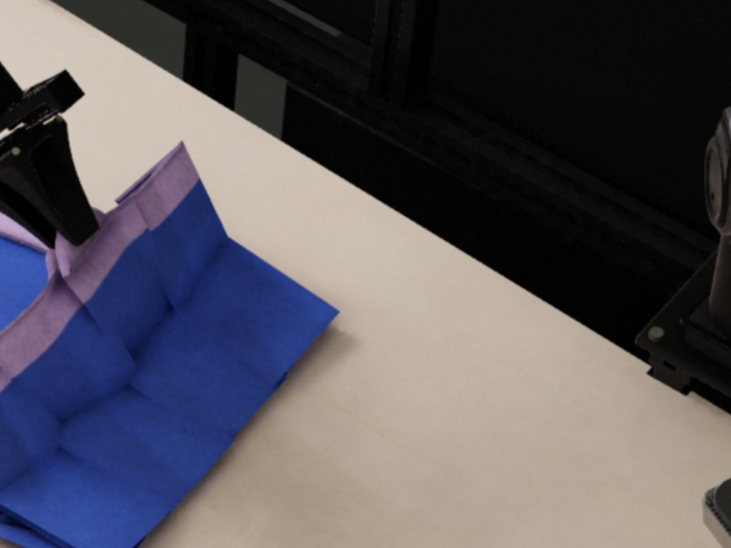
how far between the blue garment @ (117, 388) and the surface at (467, 419)
Answer: Approx. 0.22 meters
Work out how far the blue garment @ (117, 388) is from the camera's viewpoint.
Answer: Approx. 2.38 meters
Which is the closer of the two, the surface at (373, 172) or the surface at (467, 419)?
Answer: The surface at (467, 419)
Where along the depth axis is the surface at (221, 16), counting from the camera?
Answer: Approx. 2.66 meters
Give me the direct distance from the surface at (542, 454) to the surface at (302, 405).
Answer: Approx. 0.15 meters
What's the length of the vector from the surface at (221, 16) to the surface at (294, 180)?
Answer: Approx. 0.17 meters
